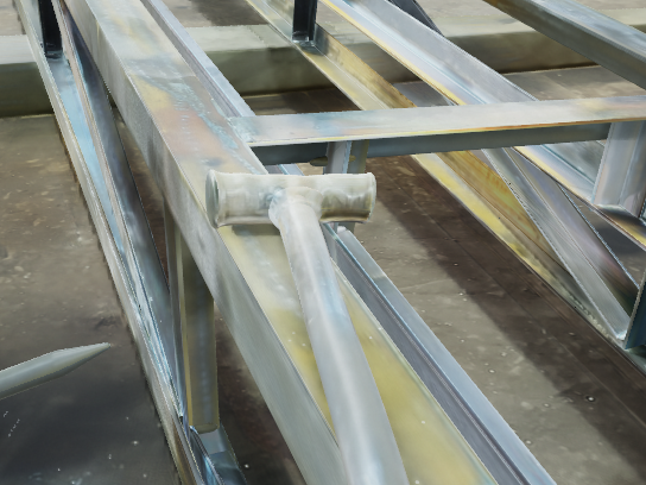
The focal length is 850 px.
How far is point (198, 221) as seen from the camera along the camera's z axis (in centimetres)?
51.0

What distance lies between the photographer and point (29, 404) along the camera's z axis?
0.902 metres

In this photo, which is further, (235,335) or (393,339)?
(393,339)

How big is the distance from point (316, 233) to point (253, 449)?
487mm

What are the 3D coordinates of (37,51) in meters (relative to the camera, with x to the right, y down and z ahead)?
(-0.491, -0.328, 1.462)

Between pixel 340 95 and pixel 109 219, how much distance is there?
2.673 feet

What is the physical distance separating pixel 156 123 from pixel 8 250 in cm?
65.6

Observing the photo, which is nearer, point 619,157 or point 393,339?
point 393,339

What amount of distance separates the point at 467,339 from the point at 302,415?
0.706m

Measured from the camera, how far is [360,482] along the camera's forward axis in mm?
301

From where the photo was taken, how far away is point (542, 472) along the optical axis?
1.582 ft

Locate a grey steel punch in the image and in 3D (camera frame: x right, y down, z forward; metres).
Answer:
[50,367], at (-0.180, 0.083, 0.564)

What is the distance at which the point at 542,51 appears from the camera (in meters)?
1.992

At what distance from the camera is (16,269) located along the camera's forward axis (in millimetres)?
1121

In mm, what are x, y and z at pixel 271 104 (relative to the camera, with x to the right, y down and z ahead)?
(-104, -277, 1701)

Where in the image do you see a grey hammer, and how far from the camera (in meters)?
(355, 401), 0.332 meters

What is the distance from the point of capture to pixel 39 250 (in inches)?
45.88

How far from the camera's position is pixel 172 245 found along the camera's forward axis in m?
0.619

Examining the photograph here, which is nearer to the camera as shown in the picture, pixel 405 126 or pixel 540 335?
pixel 405 126
